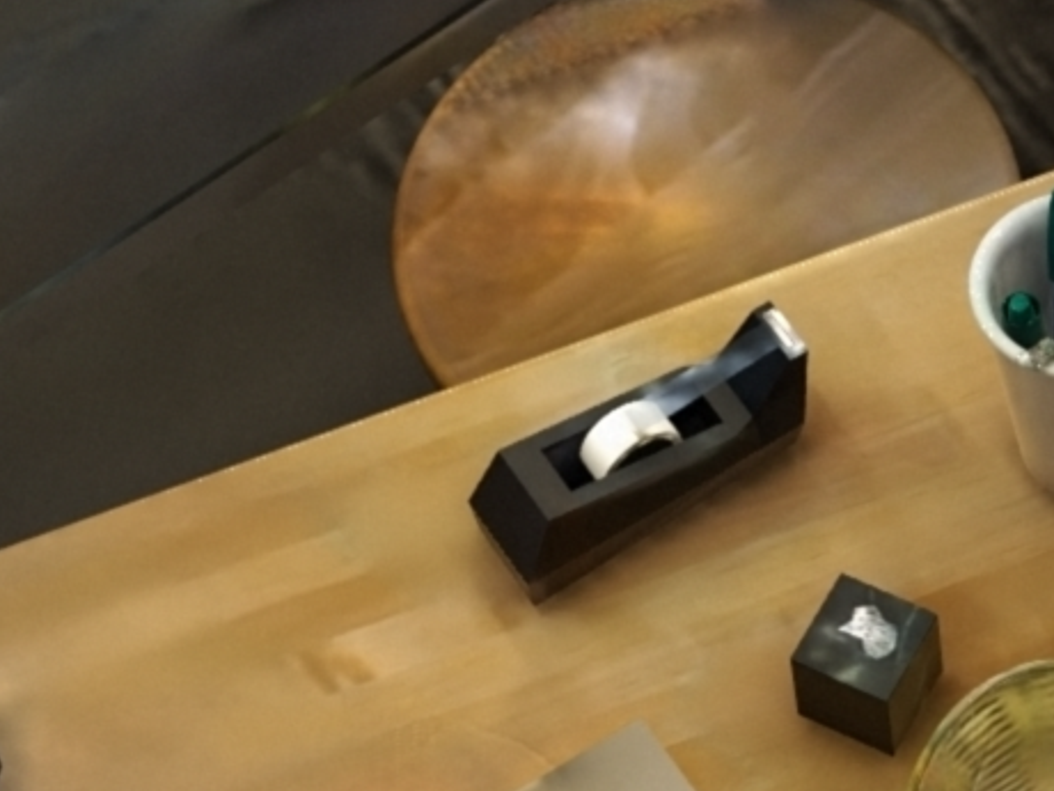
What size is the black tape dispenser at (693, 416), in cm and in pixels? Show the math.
True size ≈ 16.2 cm
Edge pixels: (490, 545), (806, 346)
Size in pixels = √((806 − 490)² + (545 − 346)²) = 373 px
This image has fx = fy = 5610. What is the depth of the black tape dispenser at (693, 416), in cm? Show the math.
Depth = focal length × true size / size in pixels = 5610 × 16.2 / 373 = 243.7 cm
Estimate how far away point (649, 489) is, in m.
2.43
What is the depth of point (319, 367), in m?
3.68
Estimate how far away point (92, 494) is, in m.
3.66
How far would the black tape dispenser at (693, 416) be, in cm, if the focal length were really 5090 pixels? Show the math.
Depth = focal length × true size / size in pixels = 5090 × 16.2 / 373 = 221.1 cm
